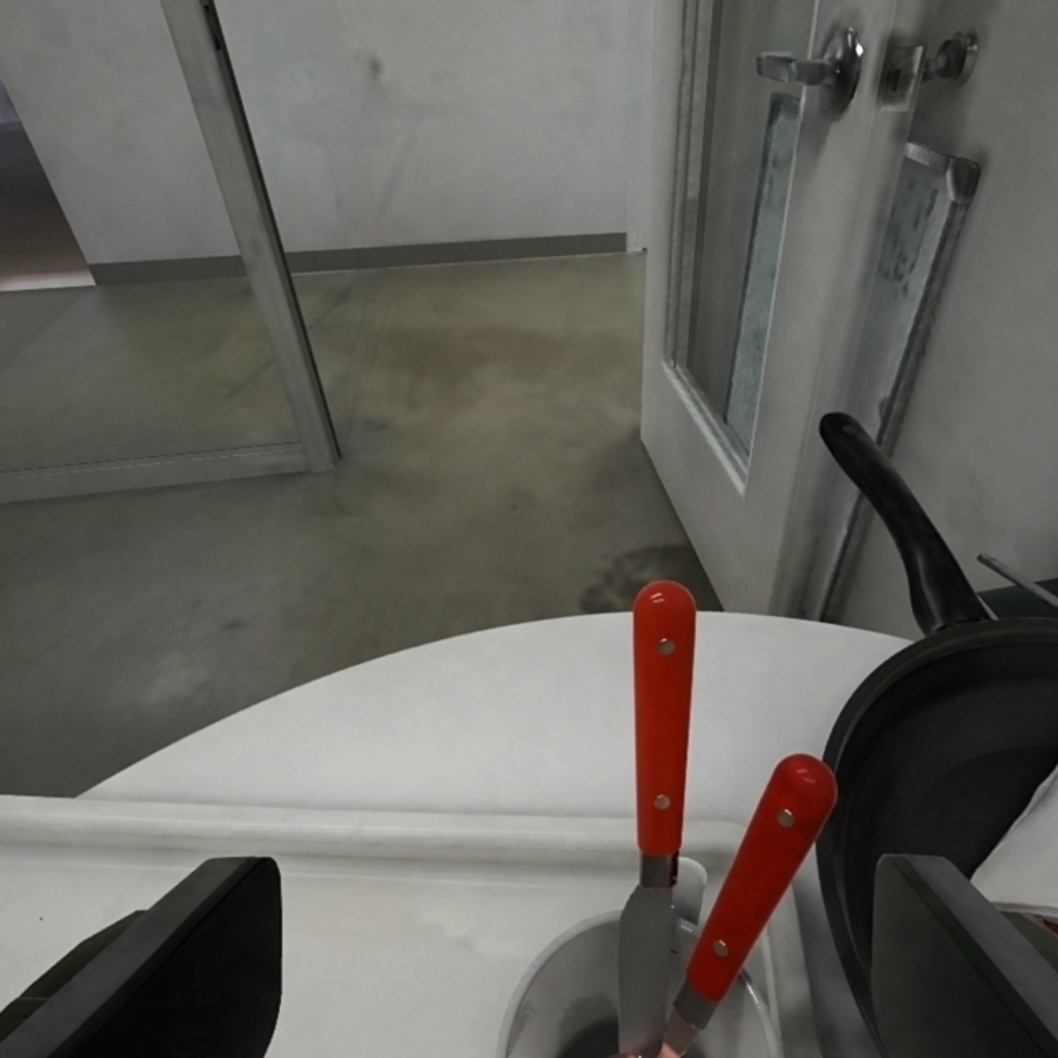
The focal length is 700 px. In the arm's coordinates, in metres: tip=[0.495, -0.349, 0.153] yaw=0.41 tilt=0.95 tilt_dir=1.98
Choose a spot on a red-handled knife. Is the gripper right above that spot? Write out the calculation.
Red-handled knife: pixel (667, 667)
Going straight down, the gripper lands: below the picture
Gap right in the picture ≈ 0.019 m
Gap up in the picture ≈ 0.087 m
Picture right, in the arm's axes = (cos(yaw), sin(yaw)) = (cos(0.41), sin(0.41)) = (0.917, 0.399)
Picture up, in the arm's axes = (-sin(yaw), cos(yaw)) = (-0.399, 0.917)
Move = gap right * picture right + gap up * picture up = 0.019 * (0.917, 0.399) + 0.087 * (-0.399, 0.917) = (-0.017, 0.087) m
Goal = tip + move = (0.495, -0.349) + (-0.017, 0.087) = (0.478, -0.262) m
Length of the move = sqrt((-0.017)^2 + 0.087^2) = 0.089 m
Lined up (within 0.02 m)? 0.089 >= 0.02, so no
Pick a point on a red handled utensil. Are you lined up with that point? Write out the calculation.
Red handled utensil: pixel (809, 805)
Going straight down, the gripper lands: below the picture
Gap right in the picture ≈ 0.057 m
Gap up in the picture ≈ 0.060 m
Picture right, in the arm's axes = (cos(yaw), sin(yaw)) = (cos(0.41), sin(0.41)) = (0.917, 0.399)
Picture up, in the arm's axes = (-sin(yaw), cos(yaw)) = (-0.399, 0.917)
Move = gap right * picture right + gap up * picture up = 0.057 * (0.917, 0.399) + 0.060 * (-0.399, 0.917) = (0.028, 0.078) m
Goal = tip + move = (0.495, -0.349) + (0.028, 0.078) = (0.523, -0.271) m
Length of the move = sqrt(0.028^2 + 0.078^2) = 0.083 m
Lined up (within 0.02 m)? 0.083 >= 0.02, so no
